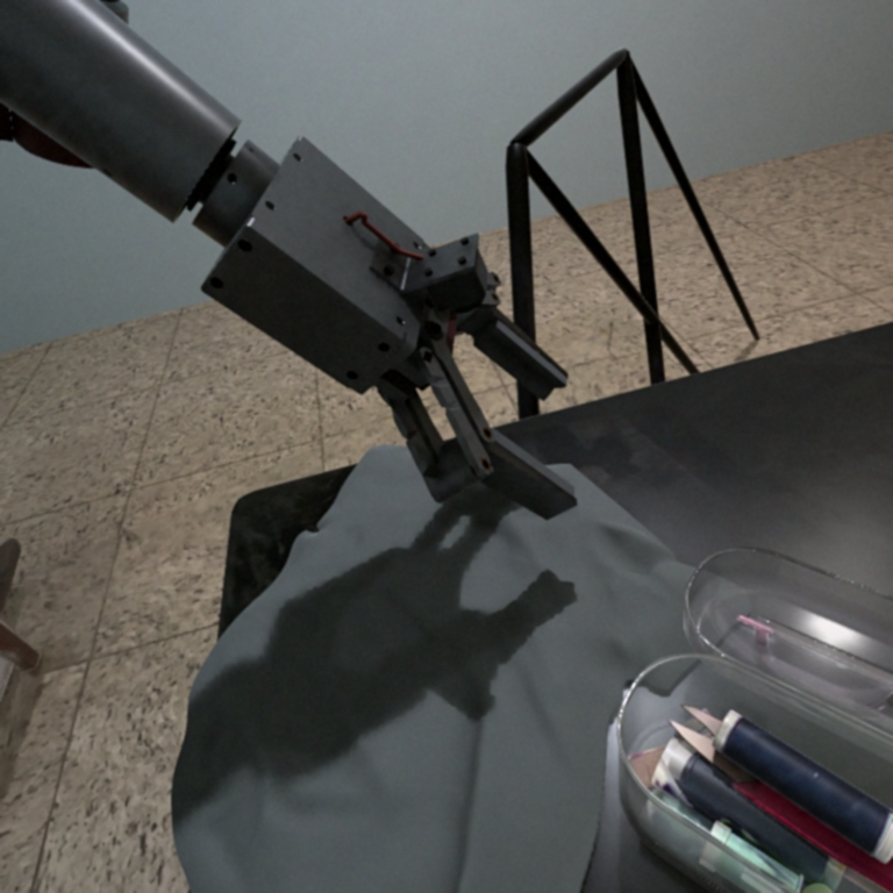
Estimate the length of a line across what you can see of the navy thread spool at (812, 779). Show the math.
True size ~ 1.6 cm
Edge pixels: (796, 804), (821, 766)
Size in pixels = sqrt((821 - 796)**2 + (804 - 766)**2) = 45 px
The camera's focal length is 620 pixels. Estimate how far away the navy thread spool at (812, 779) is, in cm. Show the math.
Depth = focal length * true size / size in pixels = 620 * 1.6 / 45 = 22.0 cm
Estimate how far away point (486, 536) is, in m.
0.38
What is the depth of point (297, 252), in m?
0.23
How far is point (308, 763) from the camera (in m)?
0.29
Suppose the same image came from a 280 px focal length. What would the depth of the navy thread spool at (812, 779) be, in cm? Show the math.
Depth = focal length * true size / size in pixels = 280 * 1.6 / 45 = 10.0 cm
